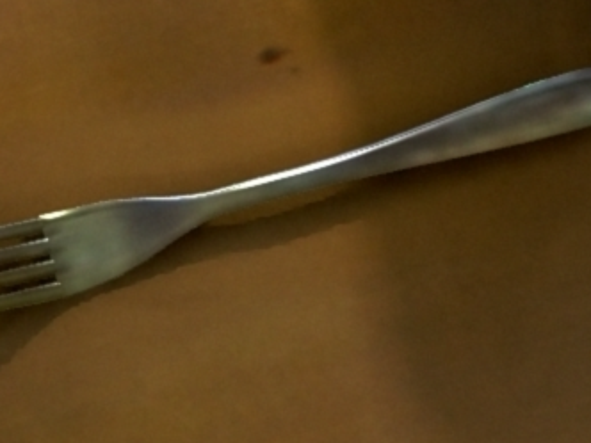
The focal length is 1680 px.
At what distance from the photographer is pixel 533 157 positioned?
406 millimetres

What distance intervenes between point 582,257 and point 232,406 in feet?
0.30

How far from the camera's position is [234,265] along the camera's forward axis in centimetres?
40.0

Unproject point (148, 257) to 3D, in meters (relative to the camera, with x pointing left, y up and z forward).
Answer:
(0.035, -0.008, 0.397)

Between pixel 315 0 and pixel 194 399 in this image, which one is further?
pixel 315 0

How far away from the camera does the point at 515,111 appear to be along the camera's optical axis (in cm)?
40.4

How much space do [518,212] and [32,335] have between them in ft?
0.39

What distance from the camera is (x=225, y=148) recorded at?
1.338 ft

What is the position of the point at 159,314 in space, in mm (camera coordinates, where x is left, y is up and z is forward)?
(32, -22, 397)

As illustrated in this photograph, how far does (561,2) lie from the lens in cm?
41.7

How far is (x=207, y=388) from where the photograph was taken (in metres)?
0.39

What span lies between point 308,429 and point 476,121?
84 millimetres

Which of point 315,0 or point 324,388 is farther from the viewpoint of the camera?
point 315,0

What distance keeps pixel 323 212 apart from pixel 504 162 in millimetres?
46

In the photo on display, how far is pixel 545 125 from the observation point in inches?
15.90

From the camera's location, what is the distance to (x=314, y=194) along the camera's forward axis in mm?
404
